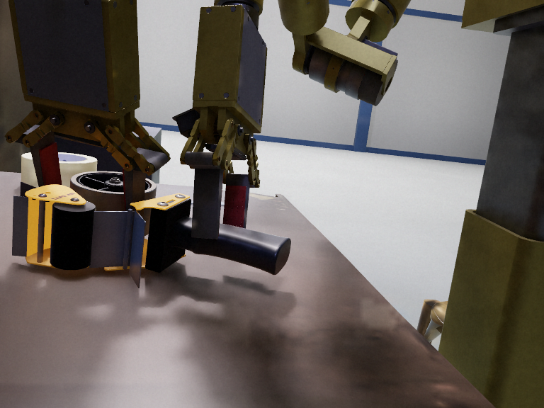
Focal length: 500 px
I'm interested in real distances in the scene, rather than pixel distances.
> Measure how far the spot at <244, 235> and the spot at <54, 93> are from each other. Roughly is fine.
8 inches.
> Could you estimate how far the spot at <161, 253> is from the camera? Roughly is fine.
18 inches.
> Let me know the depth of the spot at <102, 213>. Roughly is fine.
17 inches.
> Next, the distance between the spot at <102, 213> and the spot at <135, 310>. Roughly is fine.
4 inches.
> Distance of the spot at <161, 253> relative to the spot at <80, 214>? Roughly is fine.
3 inches.
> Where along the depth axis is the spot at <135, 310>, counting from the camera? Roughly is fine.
16 inches.
